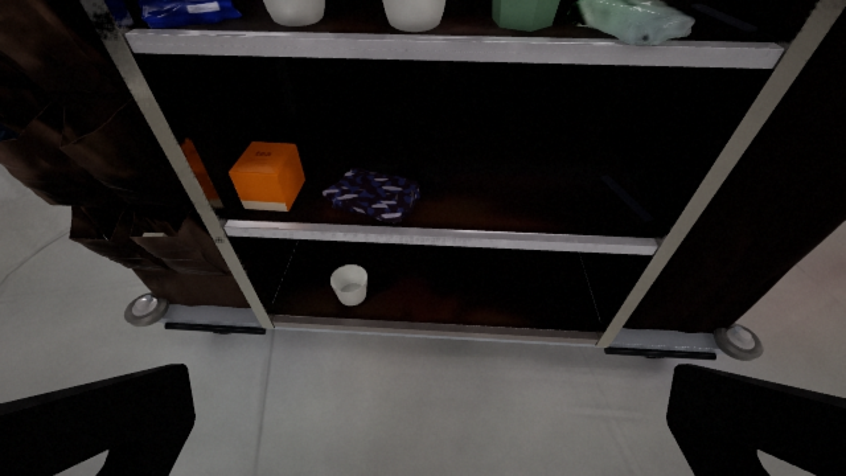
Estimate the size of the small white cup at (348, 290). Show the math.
Actual size: about 9.4 cm
Endpoints: (348, 264), (348, 305)
Size in the image = 305 - 264 = 41 px
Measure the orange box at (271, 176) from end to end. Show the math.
Actual size: about 13.3 cm
Endpoints: (228, 174), (305, 178)
Size in the image = sqrt((305 - 228)^2 + (178 - 174)^2) = 77 px
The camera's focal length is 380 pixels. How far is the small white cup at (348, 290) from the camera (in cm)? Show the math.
Depth = focal length * actual size / size in the image = 380 * 9.4 / 41 = 87.1 cm
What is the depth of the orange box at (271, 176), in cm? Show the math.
Depth = focal length * actual size / size in the image = 380 * 13.3 / 77 = 65.6 cm
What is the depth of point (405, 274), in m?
0.933
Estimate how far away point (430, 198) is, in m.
0.686
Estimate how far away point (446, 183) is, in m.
0.719
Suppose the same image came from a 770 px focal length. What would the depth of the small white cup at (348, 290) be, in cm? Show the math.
Depth = focal length * actual size / size in the image = 770 * 9.4 / 41 = 176.5 cm
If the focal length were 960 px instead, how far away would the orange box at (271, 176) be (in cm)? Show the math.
Depth = focal length * actual size / size in the image = 960 * 13.3 / 77 = 165.8 cm
